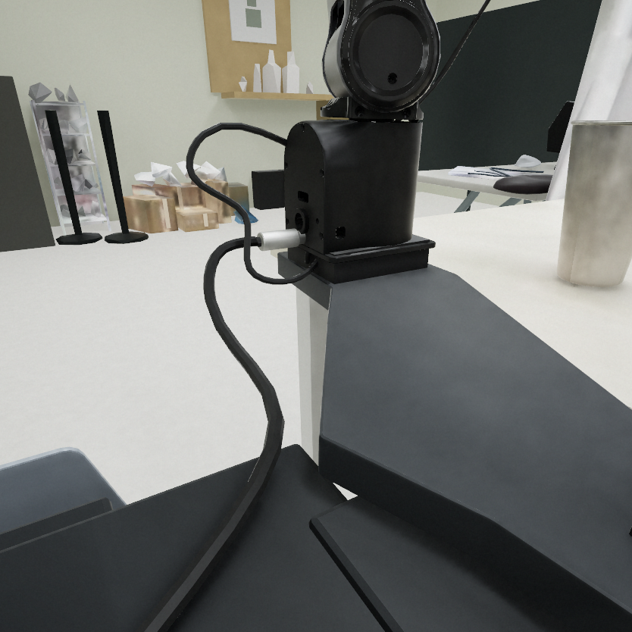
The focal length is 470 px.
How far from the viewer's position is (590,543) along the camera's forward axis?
127mm

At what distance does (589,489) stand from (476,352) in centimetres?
9.6

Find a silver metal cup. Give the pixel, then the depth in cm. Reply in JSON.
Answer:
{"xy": [607, 235], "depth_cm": 42.5}

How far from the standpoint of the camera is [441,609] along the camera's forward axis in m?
0.13

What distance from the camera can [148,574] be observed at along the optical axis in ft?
0.47

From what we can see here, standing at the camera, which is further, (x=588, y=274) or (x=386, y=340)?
(x=588, y=274)

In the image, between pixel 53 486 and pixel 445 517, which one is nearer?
pixel 445 517

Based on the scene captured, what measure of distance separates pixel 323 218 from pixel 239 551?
0.22 metres

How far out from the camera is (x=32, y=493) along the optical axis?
0.641 feet

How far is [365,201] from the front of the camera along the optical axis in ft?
1.06

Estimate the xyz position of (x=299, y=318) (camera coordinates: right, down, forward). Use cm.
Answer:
(-2.2, 0.5, 68.2)

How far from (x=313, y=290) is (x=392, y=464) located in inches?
8.08

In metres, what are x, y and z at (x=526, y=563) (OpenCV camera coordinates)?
(0.060, 0.071, 0.129)

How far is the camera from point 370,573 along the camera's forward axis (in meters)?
0.14

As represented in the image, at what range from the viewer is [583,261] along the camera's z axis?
0.44 metres

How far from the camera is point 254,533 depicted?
15.8cm

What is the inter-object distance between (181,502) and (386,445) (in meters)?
0.08

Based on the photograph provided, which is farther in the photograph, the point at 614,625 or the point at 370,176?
the point at 370,176
